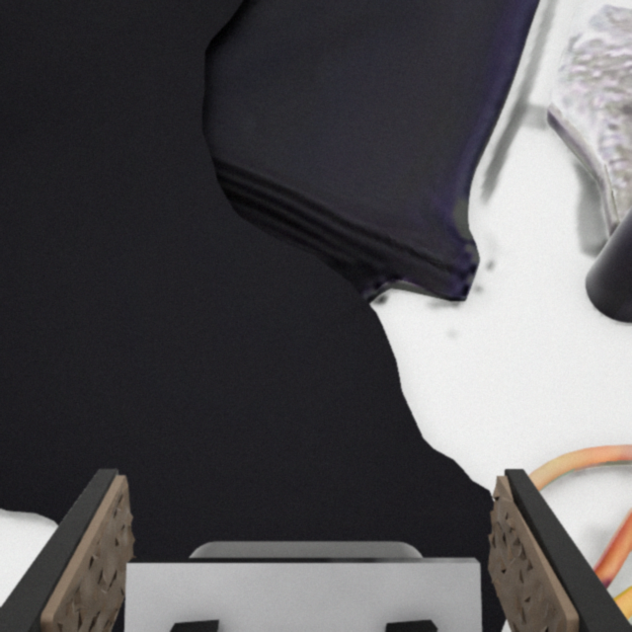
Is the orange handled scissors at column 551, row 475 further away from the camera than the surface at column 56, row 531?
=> yes
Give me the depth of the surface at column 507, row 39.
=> 45.3 centimetres
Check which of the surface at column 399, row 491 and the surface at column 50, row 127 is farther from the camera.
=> the surface at column 50, row 127
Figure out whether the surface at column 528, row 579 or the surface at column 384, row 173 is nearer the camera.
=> the surface at column 528, row 579
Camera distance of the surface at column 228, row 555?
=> 6.4 centimetres
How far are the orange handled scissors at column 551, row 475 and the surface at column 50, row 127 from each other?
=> 31.8 centimetres
